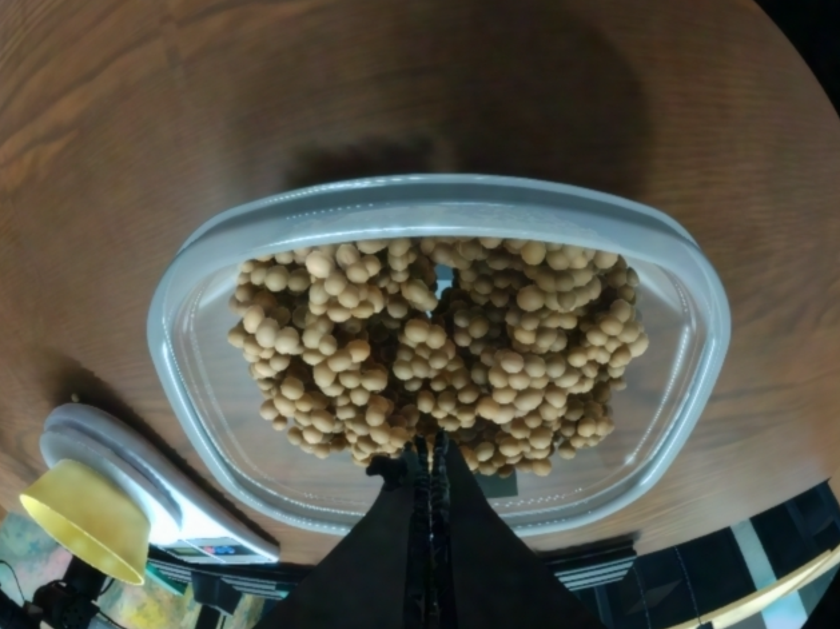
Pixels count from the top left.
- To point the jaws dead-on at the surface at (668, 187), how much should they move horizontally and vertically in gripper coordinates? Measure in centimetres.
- Right by 10.0 centimetres and up by 7.3 centimetres.
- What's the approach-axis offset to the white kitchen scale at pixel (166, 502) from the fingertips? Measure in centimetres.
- 6.4 centimetres.
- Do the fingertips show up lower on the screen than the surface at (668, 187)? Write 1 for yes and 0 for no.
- 1.
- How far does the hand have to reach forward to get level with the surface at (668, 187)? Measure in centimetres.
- 7.1 centimetres.
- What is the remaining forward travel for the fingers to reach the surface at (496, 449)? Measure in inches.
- 1.3 inches.
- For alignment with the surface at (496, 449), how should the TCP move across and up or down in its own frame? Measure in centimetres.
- Right by 2.6 centimetres and down by 2.7 centimetres.
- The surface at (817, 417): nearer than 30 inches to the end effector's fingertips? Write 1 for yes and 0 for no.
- 1
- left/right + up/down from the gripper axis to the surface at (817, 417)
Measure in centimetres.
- Right by 35.8 centimetres and down by 7.9 centimetres.
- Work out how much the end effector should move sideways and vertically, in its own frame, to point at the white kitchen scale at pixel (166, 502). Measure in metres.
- Left by 0.185 metres and down by 0.127 metres.
